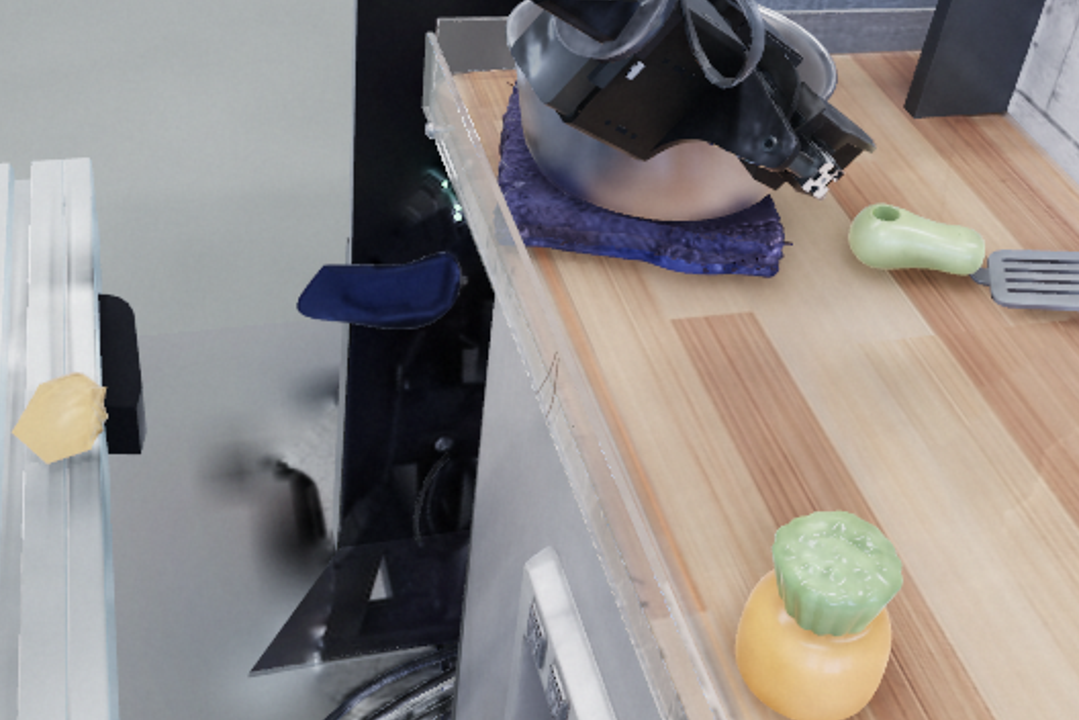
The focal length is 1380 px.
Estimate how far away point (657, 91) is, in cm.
39.2
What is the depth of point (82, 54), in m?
1.583
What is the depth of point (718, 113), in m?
0.397
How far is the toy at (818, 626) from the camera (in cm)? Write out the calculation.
Real size ≈ 5.3 cm
Edges: (783, 715), (862, 519)
Size in pixels = √((862 - 783)² + (715 - 519)²) = 211 px
Distance = focal length × real size / size in pixels = 1380 × 5.3 / 211 = 34.7 cm
